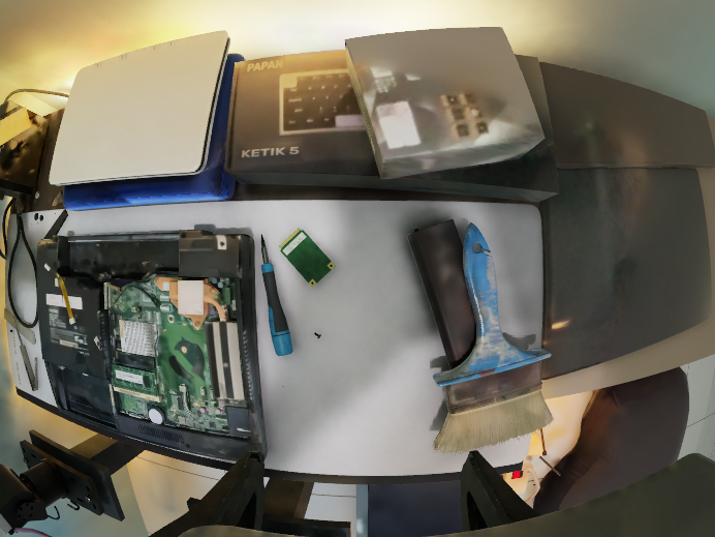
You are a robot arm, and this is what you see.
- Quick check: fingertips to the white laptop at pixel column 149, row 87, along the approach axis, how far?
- 25.9 centimeters
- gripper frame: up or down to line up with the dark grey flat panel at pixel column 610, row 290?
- down
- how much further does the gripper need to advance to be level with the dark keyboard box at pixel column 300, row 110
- 24.8 centimeters
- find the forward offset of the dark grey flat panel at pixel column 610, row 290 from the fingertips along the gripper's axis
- 20.1 centimeters
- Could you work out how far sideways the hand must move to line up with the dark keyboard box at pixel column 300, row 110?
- left by 5.9 centimeters
